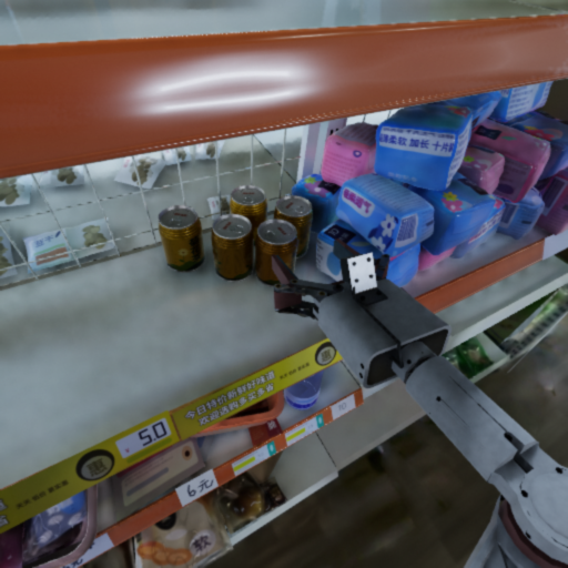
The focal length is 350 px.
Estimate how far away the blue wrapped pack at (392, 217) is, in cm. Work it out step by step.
True size ≈ 13.8 cm
Edge pixels: (346, 180), (422, 241)
Size in pixels = √((422 - 346)² + (241 - 180)²) = 97 px
Depth = focal length · true size / size in pixels = 350 · 13.8 / 97 = 49.8 cm
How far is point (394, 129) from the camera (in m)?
0.460
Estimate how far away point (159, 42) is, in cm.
14.6
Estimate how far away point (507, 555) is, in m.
0.207
